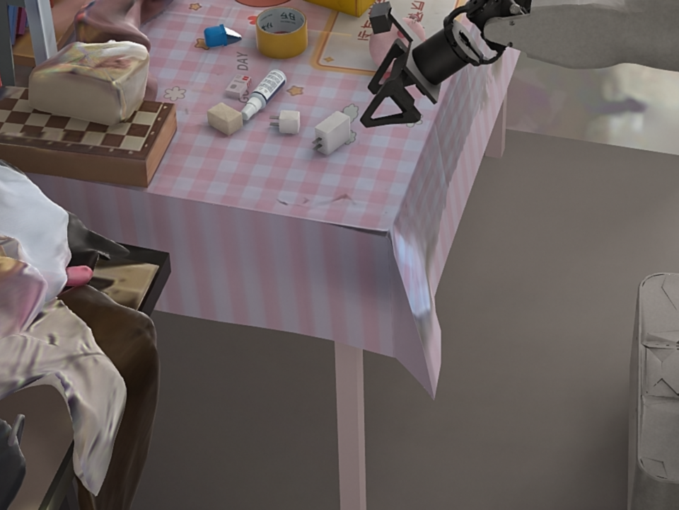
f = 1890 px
<question>For this image, determine the depth of the cream block at <225, 115>. Report lengths in m.</question>
<answer>2.88 metres</answer>
<question>Give me the depth of point <666, 304>. Report lengths in m.</question>
<answer>3.29 metres</answer>
<question>camera to the white charger at <327, 134> distance pls
Report lengths in m.</question>
<answer>2.82 metres</answer>
<question>Tell me whether point <436, 48> is closer to the camera than the yellow tape roll at <277, 49>. Yes or no?</question>
<answer>yes</answer>
<question>I need to know: is point <298, 16> nearer the camera than point <131, 370> is? Yes or no?</question>
<answer>no</answer>
<question>Say the depth of the tissue pack at <114, 74>. Report lengths in m.</question>
<answer>2.79 metres</answer>
<question>For this image, is point <645, 358> less than 1.5 metres away from the camera? Yes or no?</question>
<answer>no</answer>
